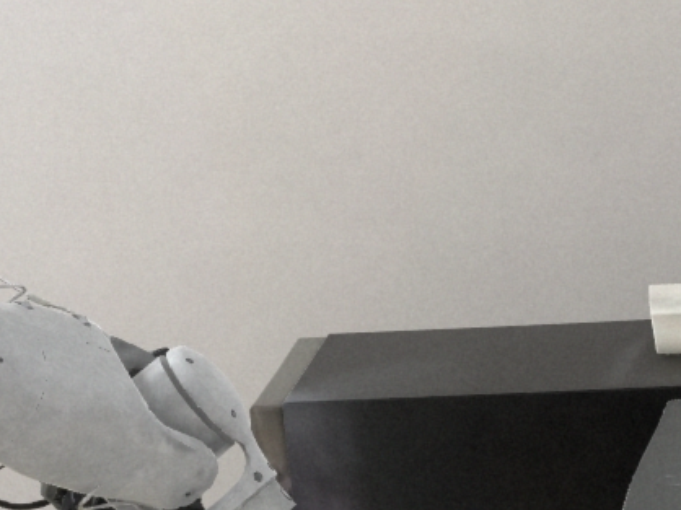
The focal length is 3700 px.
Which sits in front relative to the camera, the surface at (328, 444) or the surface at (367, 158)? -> The surface at (328, 444).
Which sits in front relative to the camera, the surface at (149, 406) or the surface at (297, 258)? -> The surface at (149, 406).
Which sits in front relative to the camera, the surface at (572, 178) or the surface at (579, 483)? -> The surface at (579, 483).
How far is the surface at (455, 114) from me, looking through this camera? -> 4.26 metres.
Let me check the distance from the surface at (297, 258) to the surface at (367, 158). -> 0.15 metres.
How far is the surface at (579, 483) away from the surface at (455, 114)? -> 1.49 metres.
